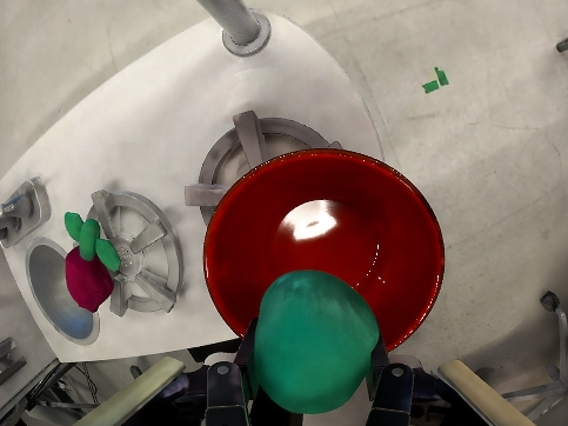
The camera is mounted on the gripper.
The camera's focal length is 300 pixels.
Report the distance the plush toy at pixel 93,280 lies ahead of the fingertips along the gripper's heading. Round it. 0.07m in the pointing direction.
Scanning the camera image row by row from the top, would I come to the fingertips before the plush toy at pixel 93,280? No.
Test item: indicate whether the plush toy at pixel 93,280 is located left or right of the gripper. Easy: left.
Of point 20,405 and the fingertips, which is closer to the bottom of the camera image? Point 20,405 is nearer the bottom of the camera image than the fingertips.
